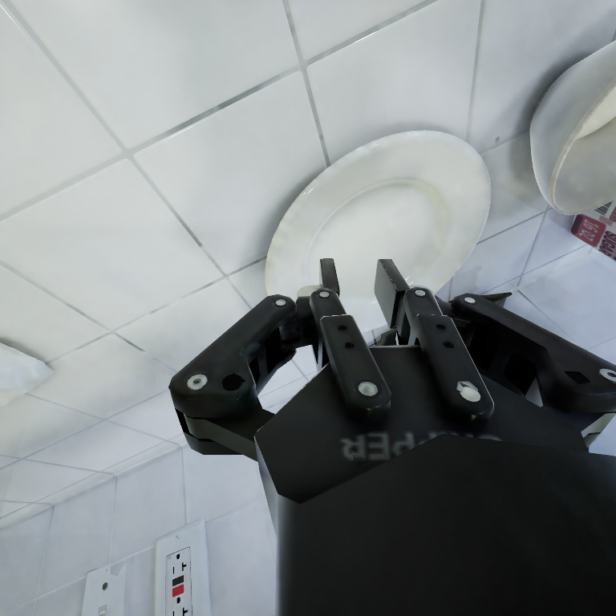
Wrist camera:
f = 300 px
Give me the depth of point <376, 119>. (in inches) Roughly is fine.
8 in
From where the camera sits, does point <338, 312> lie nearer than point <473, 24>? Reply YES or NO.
YES
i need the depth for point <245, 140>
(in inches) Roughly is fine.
7 in
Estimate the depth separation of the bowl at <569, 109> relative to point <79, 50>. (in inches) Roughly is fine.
2 in
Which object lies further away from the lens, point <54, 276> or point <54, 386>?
point <54, 386>
